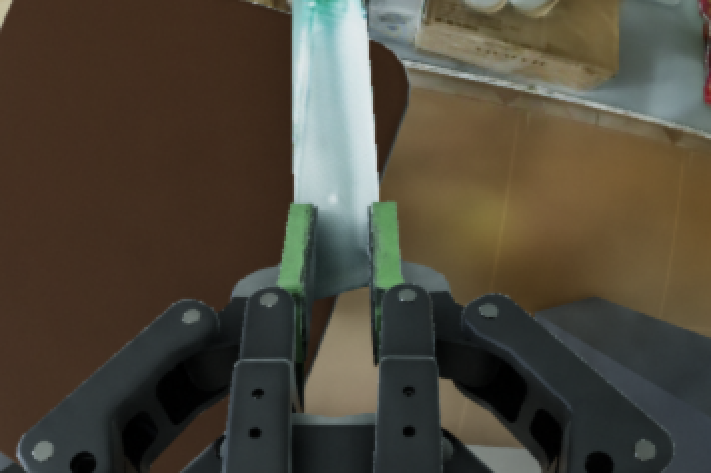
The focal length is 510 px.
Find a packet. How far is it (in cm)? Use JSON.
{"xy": [325, 87], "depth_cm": 15.9}
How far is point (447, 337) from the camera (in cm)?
11.1
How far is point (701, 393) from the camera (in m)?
0.406
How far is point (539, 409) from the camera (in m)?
0.097
